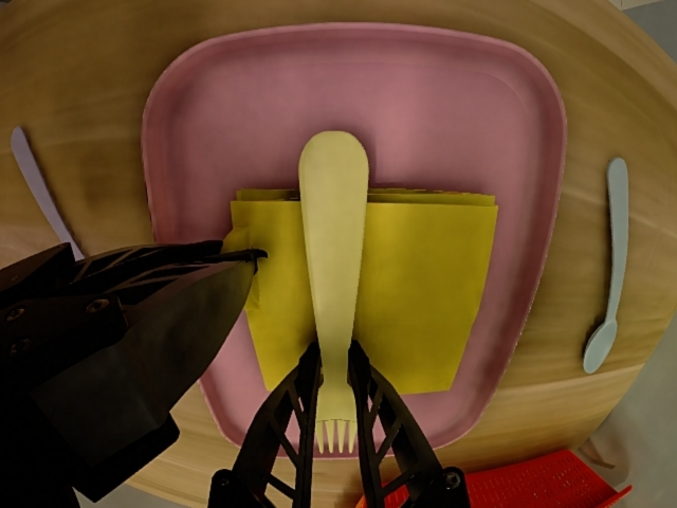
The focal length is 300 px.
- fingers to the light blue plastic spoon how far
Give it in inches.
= 6.9
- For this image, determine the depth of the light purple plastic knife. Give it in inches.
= 3.9
